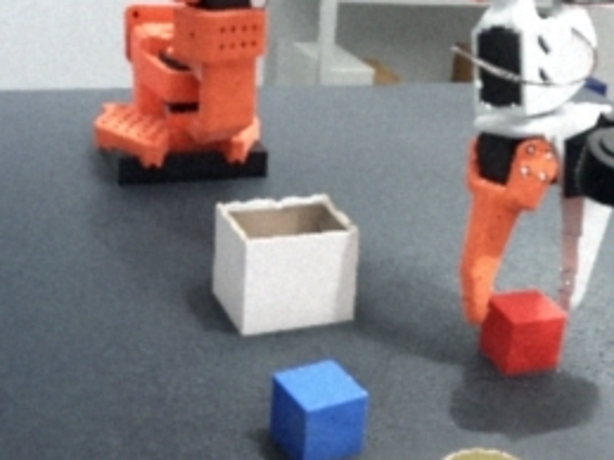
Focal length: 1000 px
Of the box @ (285, 276) and the blue cube @ (318, 420), the one sitting further away is the box.
The photo places the red cube @ (527, 342) at a depth of 48 cm.
Of the spot at (178, 179) and the spot at (224, 349), the lower depth value goes to the spot at (224, 349).
The camera sees the spot at (69, 394) at a depth of 45 cm.
The z-distance from the camera to the spot at (366, 368) is 48 cm.
The straight-line distance between the spot at (155, 233) and the blue cube @ (318, 420) is 24 cm.
Seen from the camera, the spot at (169, 48) lies at a depth of 67 cm.
